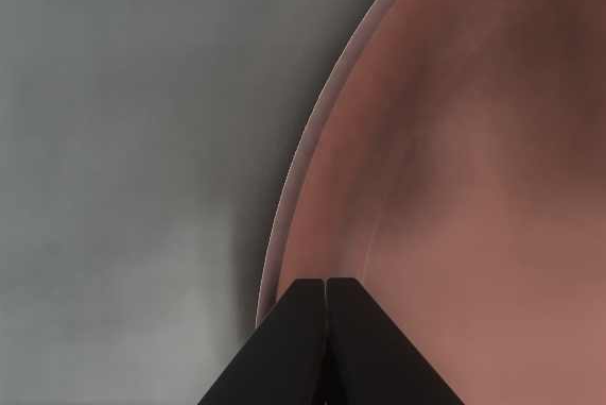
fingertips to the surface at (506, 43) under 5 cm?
No.
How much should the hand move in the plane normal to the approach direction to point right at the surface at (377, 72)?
Right by 0.9 cm, then up by 2.5 cm.
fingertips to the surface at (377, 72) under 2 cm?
No.
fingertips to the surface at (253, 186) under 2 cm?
No.
